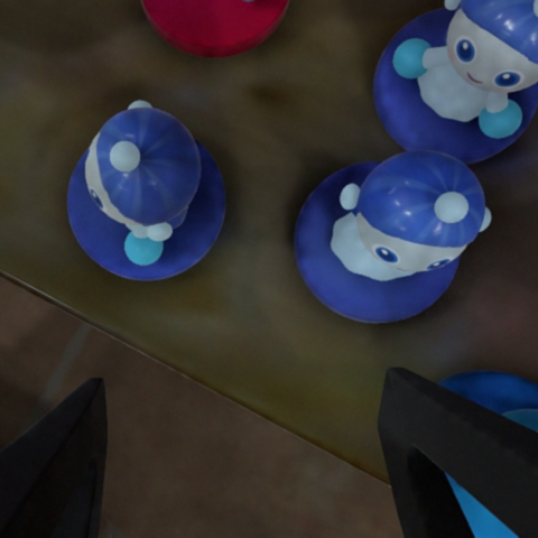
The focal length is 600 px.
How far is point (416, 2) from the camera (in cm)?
17.7
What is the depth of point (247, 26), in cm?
17.1
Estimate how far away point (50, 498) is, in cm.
7.3
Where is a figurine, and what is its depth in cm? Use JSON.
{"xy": [380, 250], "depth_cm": 13.1}
